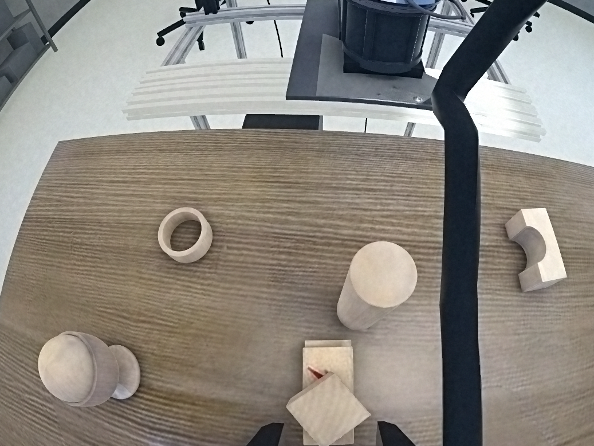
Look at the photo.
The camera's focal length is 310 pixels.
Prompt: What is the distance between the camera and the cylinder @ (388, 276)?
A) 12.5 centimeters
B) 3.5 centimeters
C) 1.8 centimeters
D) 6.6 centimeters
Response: A) 12.5 centimeters

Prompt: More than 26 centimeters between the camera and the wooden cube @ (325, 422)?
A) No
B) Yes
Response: A) No

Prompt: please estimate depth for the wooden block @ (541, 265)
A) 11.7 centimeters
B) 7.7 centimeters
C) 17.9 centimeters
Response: C) 17.9 centimeters

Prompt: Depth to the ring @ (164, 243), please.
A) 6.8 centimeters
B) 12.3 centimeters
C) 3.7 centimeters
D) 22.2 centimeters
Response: D) 22.2 centimeters

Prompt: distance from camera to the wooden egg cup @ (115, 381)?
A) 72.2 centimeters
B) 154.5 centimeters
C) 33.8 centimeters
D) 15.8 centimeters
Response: D) 15.8 centimeters

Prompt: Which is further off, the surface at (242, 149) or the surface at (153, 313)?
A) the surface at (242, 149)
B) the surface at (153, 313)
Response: A) the surface at (242, 149)

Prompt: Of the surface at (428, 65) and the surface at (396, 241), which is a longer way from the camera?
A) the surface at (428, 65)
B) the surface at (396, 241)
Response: A) the surface at (428, 65)

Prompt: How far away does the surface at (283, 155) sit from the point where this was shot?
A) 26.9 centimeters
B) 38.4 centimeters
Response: A) 26.9 centimeters

